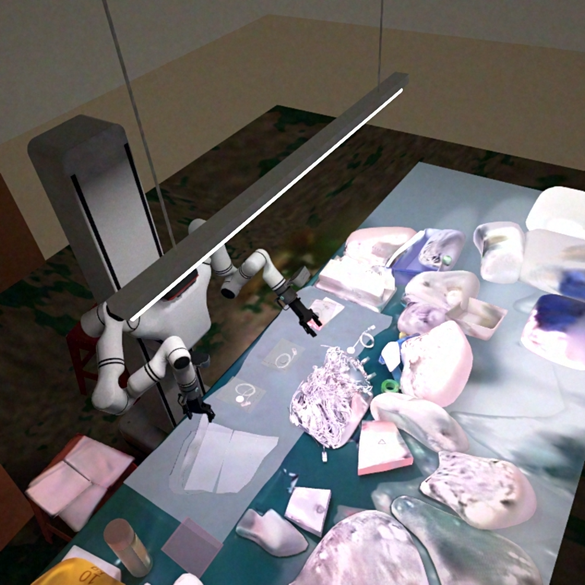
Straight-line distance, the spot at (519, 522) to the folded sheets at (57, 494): 5 feet.
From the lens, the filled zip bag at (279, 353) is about 7 feet away.
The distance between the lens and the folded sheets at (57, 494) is 6 feet.
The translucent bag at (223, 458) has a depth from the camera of 5 feet.
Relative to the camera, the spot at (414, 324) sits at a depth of 7 feet.
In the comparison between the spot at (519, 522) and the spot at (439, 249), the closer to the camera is the spot at (519, 522).
